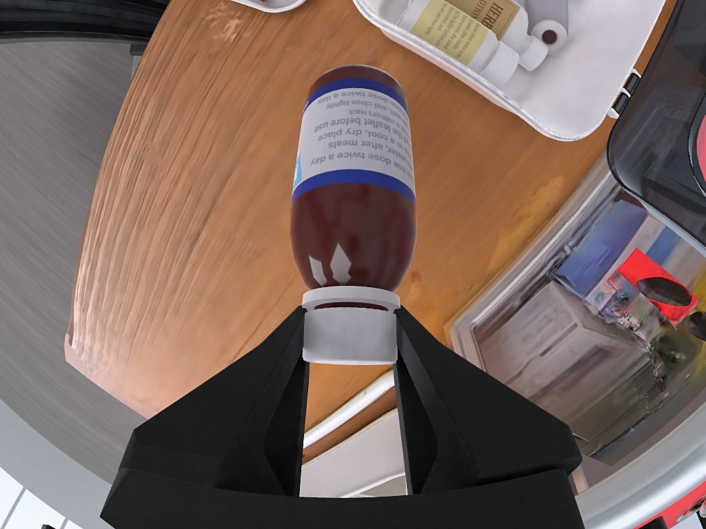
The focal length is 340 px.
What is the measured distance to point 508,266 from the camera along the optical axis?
299 millimetres

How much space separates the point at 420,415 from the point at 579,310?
20.7 centimetres

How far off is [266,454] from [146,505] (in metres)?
0.058

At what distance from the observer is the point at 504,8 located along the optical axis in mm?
173

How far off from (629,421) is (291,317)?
0.880 ft

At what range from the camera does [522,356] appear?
0.257m

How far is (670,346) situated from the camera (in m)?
0.169

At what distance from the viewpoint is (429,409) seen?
0.213ft

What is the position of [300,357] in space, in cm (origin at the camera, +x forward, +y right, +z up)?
(10.5, -1.7, -3.0)

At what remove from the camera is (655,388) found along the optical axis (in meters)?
0.165

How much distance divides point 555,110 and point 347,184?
7.05 inches

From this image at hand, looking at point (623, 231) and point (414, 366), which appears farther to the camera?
point (623, 231)

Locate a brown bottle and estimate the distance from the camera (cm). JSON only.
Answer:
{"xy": [352, 103], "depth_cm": 11.1}

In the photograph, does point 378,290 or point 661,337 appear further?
point 661,337

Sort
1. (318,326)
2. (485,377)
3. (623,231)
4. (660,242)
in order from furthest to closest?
(623,231), (660,242), (318,326), (485,377)

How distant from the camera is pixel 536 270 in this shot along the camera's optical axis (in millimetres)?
269

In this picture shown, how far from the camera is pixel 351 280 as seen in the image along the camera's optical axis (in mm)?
99

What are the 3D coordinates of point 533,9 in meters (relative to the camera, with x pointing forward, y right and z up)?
(0.174, 0.132, 0.186)
